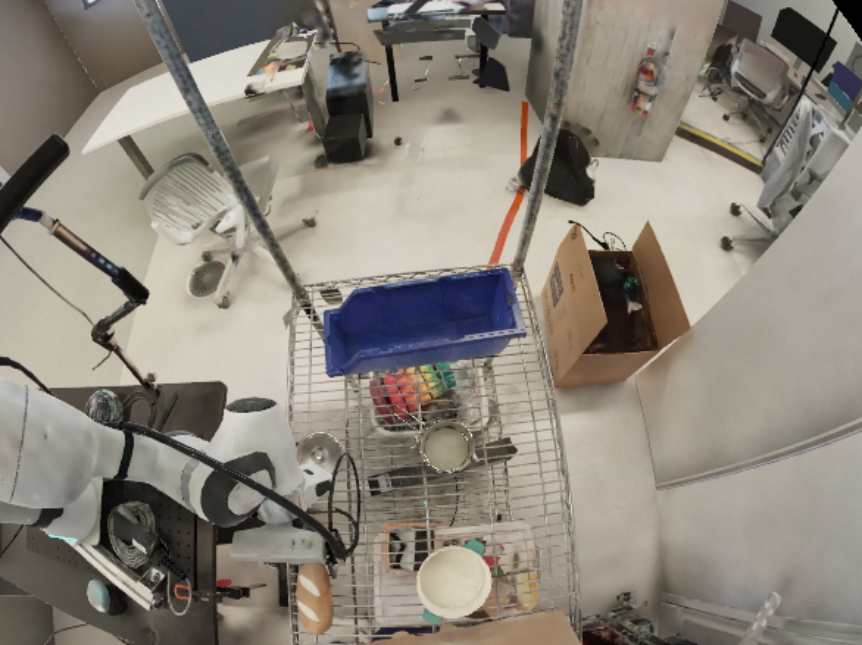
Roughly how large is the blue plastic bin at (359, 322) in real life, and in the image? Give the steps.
Actual size ≈ 37.1 cm
Edges: (323, 336), (520, 308)
Size in the image = √((520 − 323)² + (336 − 308)²) = 199 px
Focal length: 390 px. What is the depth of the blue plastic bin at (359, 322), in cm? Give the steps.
Distance = focal length × actual size ÷ size in the image = 390 × 37.1 ÷ 199 = 72.7 cm
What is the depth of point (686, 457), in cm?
103.3
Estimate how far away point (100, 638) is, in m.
0.801
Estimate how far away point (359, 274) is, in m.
1.756
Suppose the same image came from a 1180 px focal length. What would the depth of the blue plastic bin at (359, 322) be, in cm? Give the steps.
Distance = focal length × actual size ÷ size in the image = 1180 × 37.1 ÷ 199 = 220.0 cm
